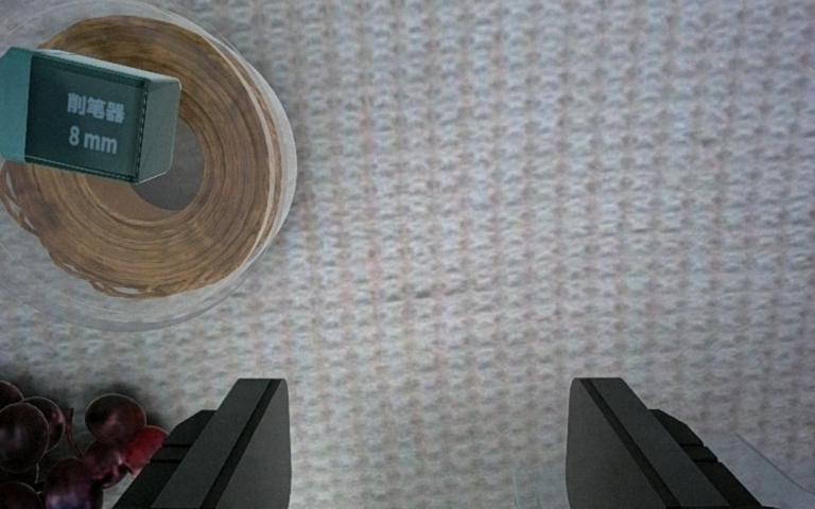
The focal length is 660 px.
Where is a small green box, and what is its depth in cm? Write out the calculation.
Pixel: (75, 119)
Edges: (89, 174), (111, 62)
Span in the image = sqrt((111 - 89)^2 + (174 - 62)^2) = 114 px
Physical span: about 2.6 cm
Distance = focal length * physical span / span in the image = 660 * 2.6 / 114 = 15.1 cm
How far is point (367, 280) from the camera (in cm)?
24.2
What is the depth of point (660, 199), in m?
0.235
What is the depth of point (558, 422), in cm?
25.8
